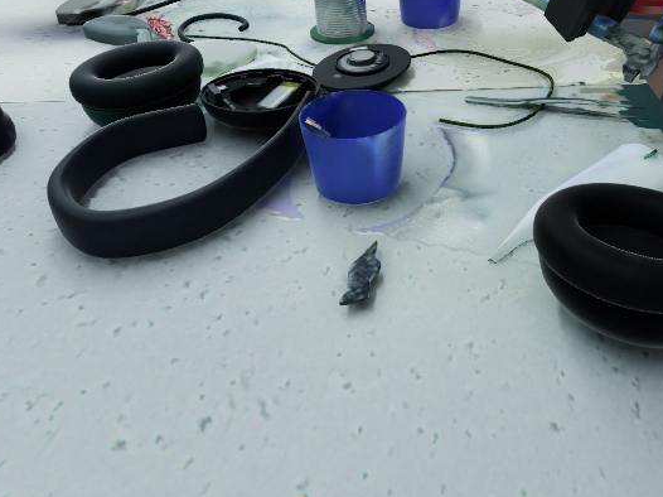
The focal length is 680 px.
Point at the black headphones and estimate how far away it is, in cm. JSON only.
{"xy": [117, 233], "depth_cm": 37.4}
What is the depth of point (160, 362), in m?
0.325
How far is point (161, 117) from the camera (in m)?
0.475
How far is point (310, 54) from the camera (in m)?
0.625
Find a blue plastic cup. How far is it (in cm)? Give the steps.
Location: (352, 122)
Opposite edges: (305, 146), (404, 146)
Size in pixels = 404 - 305 = 99 px
Physical size ≈ 6.0 cm
Distance from the camera = focal length · physical size / size in pixels = 680 · 6.0 / 99 = 41.2 cm
